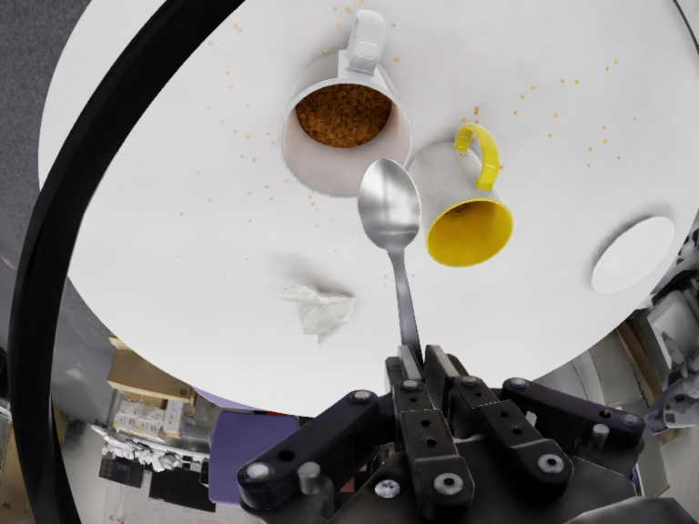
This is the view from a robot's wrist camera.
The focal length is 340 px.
The z-distance from the camera to the silver spoon near <398, 196> is 185 millimeters.
From the lens, the white mug near <441, 171> is about 282 millimeters away.
The white plate near <639, 255> lies at roughly 446 millimeters from the camera.
The front-to-back separation from point <499, 440> back to point <514, 230> is 331 millimeters.
